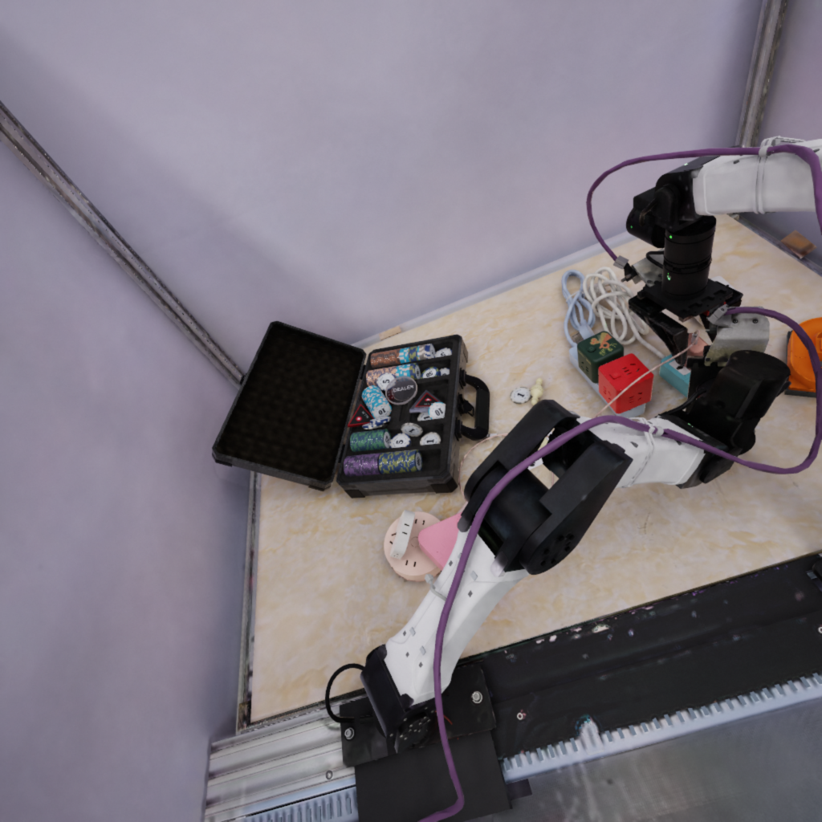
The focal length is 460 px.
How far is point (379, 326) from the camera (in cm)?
110.4
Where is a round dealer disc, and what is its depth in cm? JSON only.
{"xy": [404, 384], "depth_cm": 88.2}
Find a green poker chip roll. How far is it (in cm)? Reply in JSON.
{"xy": [368, 437], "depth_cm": 82.2}
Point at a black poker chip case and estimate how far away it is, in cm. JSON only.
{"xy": [294, 408], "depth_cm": 86.7}
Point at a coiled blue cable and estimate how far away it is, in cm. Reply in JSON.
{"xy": [583, 328], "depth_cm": 85.9}
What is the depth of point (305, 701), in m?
0.65
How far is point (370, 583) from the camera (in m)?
0.73
